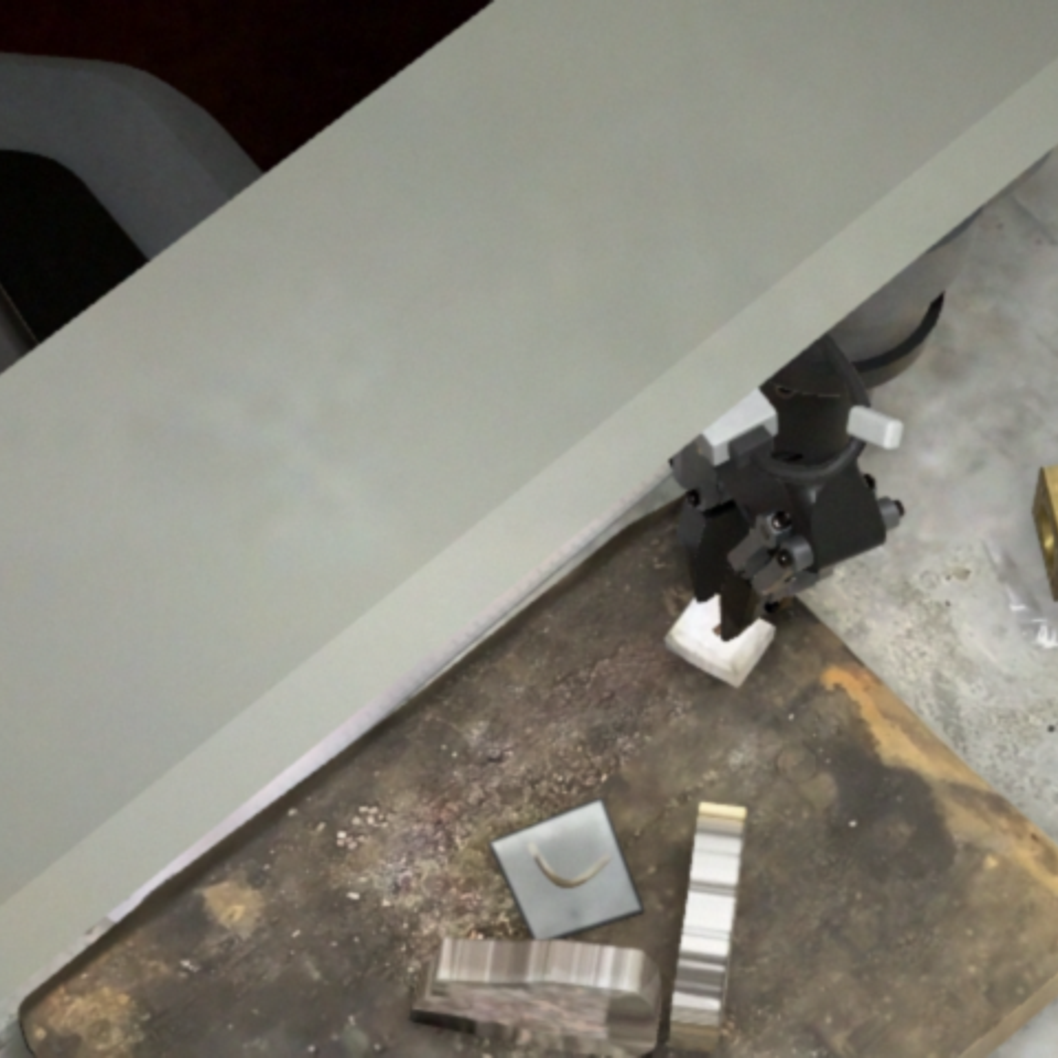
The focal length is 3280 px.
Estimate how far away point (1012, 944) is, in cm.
105.5
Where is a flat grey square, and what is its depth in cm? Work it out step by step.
Pixel: (587, 823)
Edges: (544, 818), (587, 932)
Span in the image = sqrt((587 - 544)^2 + (932 - 818)^2) = 122 px
Real span ≈ 4.2 cm
Distance from the camera = focal length * real span / span in the image = 3280 * 4.2 / 122 = 112.9 cm
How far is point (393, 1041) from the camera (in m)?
1.06
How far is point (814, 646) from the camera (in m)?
1.11
